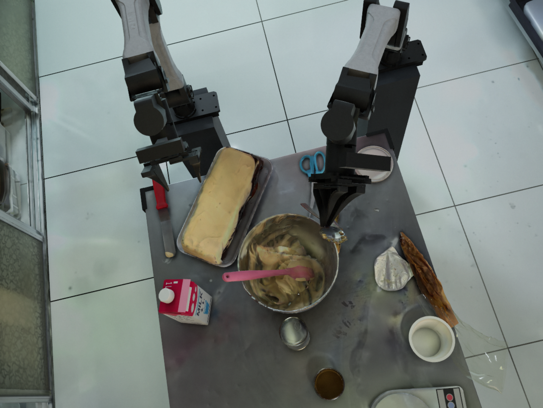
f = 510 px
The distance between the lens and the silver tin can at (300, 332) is 1142 mm.
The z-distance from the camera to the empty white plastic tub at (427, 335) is 1202 mm.
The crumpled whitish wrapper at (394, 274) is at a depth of 1259 mm.
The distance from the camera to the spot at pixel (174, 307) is 1097 mm.
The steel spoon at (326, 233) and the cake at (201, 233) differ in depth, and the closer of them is the steel spoon.
